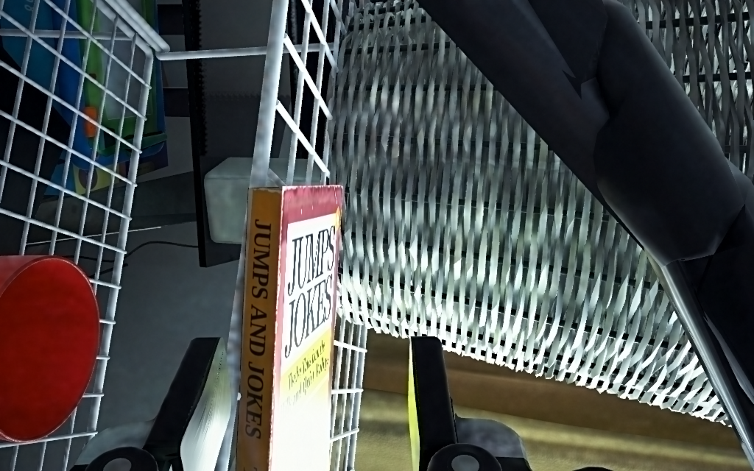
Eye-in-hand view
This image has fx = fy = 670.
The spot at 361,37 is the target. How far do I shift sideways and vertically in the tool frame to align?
0.5 centimetres to the right / 4.4 centimetres up
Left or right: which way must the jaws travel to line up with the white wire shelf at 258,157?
Left
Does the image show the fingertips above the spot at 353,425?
Yep
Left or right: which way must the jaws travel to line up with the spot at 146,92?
Left
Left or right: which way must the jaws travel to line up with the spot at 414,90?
Right
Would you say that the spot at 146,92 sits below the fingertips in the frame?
Nope
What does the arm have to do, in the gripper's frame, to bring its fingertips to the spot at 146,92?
17.3 centimetres to the left / 2.2 centimetres down / 41.2 centimetres forward
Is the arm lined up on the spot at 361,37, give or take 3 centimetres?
Nope
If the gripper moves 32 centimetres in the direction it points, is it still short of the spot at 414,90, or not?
Nope
